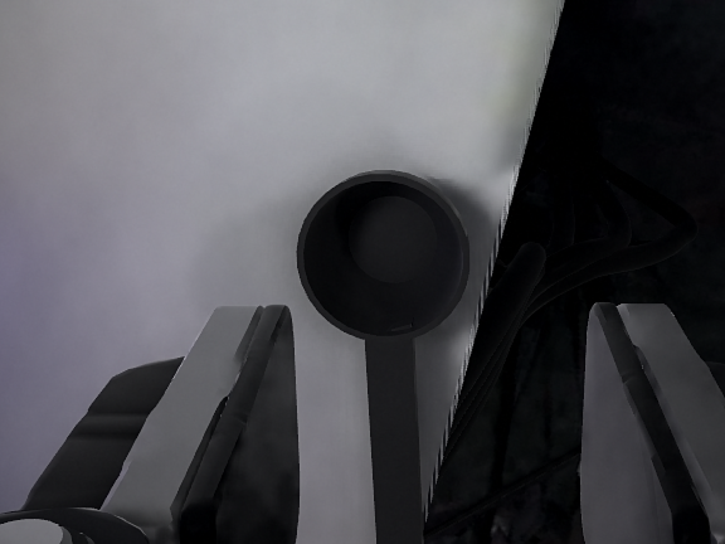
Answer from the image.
Check whether the surface at column 62, row 79 lies right of the TCP. Yes or no?

No

How far across, left or right, is the surface at column 370, row 158 from the jaws?

Left by 1.0 cm

What about the surface at column 203, row 64, within 3 cm of the jaw tips? Yes or no?

No

How far must I push the gripper forward so the fingertips line up with the surface at column 370, row 158?

6.6 cm

in gripper-cam coordinates, is the surface at column 62, row 79 an up move or a down move?

Up

Please estimate how far the surface at column 62, row 79 lies ahead of the gripper tips along its pointing axis.

7.0 cm

